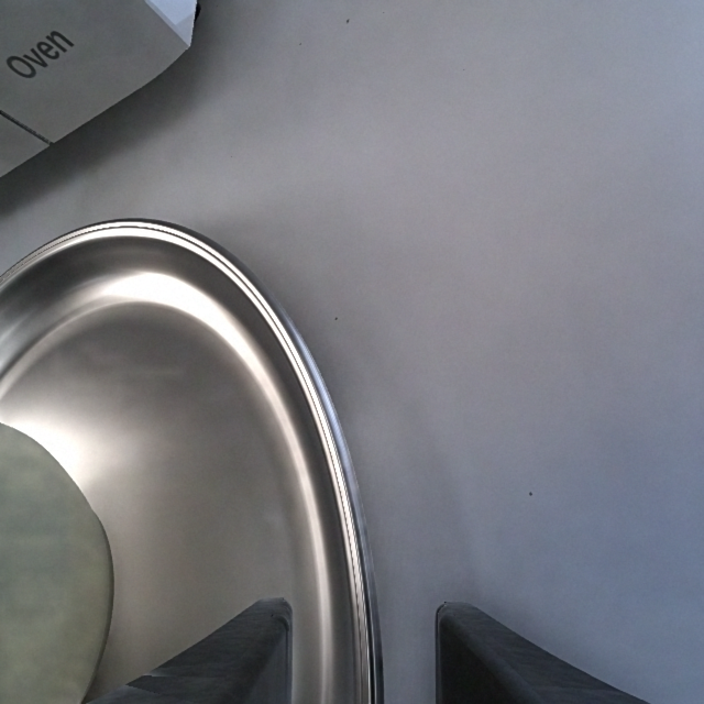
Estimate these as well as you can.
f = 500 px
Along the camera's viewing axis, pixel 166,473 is 14.6 centimetres out.
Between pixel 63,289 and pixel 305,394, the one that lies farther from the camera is pixel 63,289.
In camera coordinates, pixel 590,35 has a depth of 11.8 centimetres.
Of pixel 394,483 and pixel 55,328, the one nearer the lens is pixel 394,483.
